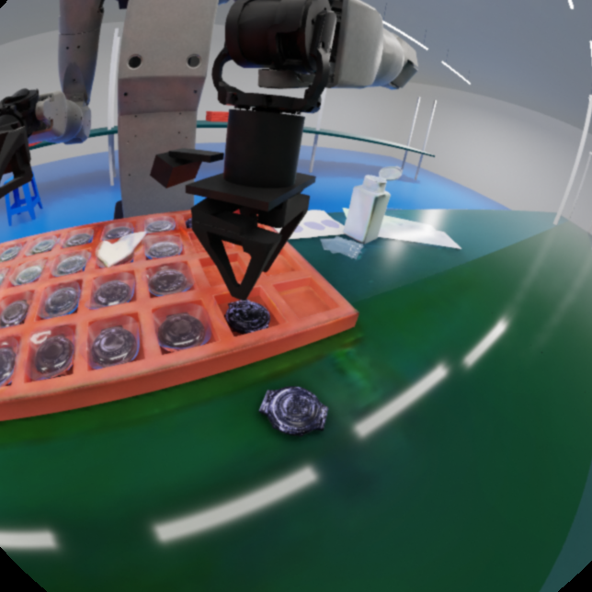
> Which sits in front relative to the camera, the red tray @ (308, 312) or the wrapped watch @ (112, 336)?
The wrapped watch.
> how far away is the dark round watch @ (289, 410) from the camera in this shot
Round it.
0.22 m.
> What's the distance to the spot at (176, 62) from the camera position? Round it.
0.37 m.
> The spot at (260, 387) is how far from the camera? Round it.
0.24 m.
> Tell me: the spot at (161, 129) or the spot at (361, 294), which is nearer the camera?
The spot at (361, 294).
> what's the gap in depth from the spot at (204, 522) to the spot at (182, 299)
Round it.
0.14 m.
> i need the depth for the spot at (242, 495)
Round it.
0.16 m.
